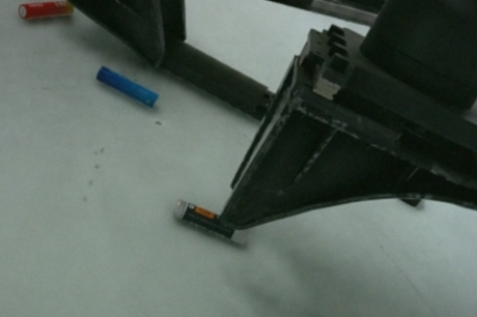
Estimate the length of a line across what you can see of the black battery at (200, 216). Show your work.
True size ~ 4.3 cm
Opposite edges: (175, 206), (247, 237)
Apparent size = sqrt((247 - 175)**2 + (237 - 206)**2) = 78 px
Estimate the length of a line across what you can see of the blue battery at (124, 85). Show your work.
True size ~ 4.5 cm
Opposite edges: (98, 72), (158, 103)
Apparent size = sqrt((158 - 98)**2 + (103 - 72)**2) = 68 px
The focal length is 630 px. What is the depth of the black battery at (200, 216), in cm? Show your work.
Distance from the camera = focal length * true size / apparent size = 630 * 4.3 / 78 = 34.7 cm
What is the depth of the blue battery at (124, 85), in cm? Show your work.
Distance from the camera = focal length * true size / apparent size = 630 * 4.5 / 68 = 41.7 cm
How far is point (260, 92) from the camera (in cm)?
46.9
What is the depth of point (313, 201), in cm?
30.4
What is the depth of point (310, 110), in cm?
26.7
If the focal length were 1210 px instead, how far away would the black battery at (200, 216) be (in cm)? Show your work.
Distance from the camera = focal length * true size / apparent size = 1210 * 4.3 / 78 = 66.7 cm
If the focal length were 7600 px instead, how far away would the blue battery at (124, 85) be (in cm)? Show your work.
Distance from the camera = focal length * true size / apparent size = 7600 * 4.5 / 68 = 502.9 cm
